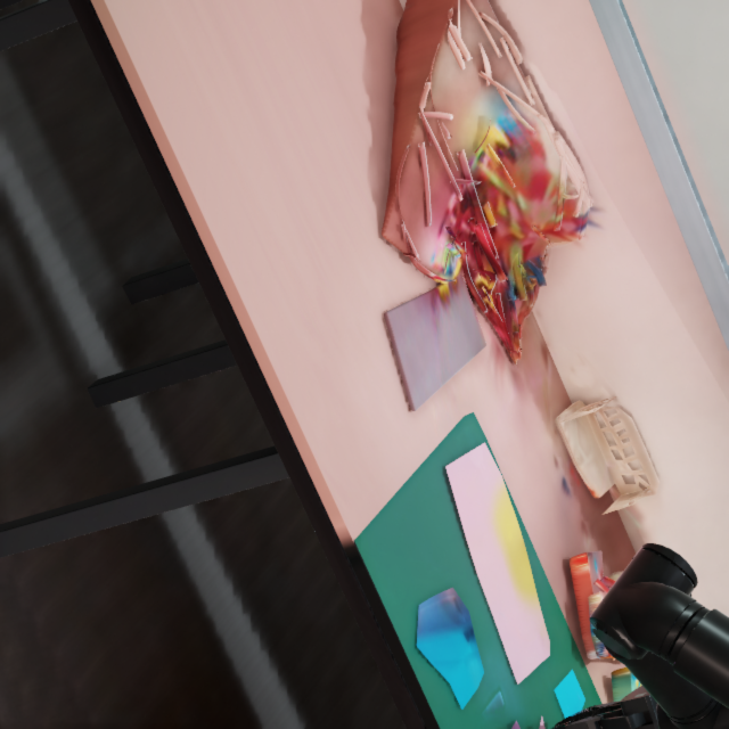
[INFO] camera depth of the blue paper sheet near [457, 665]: 3.4 meters.
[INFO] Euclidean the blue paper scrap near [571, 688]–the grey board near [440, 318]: 0.5 meters.
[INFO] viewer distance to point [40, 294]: 4.2 meters.
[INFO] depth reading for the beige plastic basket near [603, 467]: 3.9 meters.
